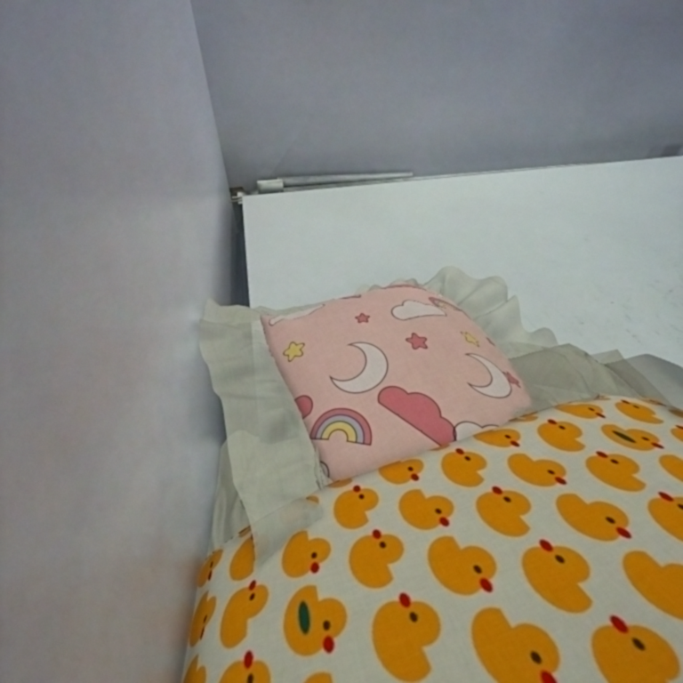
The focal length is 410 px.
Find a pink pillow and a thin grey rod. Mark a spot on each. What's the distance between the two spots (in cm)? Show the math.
Pink pillow: at (343, 386), depth ~ 18.6 cm
Thin grey rod: at (325, 179), depth ~ 47.2 cm
Offset in the image plane ~ 20.7 cm
Depth offset = 47.2 - 18.6 = 28.6 cm
Distance = sqrt(offset in the image plane**2 + depth offset**2) = sqrt(20.7**2 + 28.6**2) = 35.3 cm
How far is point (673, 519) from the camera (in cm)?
11.8
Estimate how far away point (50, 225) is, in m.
0.08
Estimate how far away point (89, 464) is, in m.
0.09
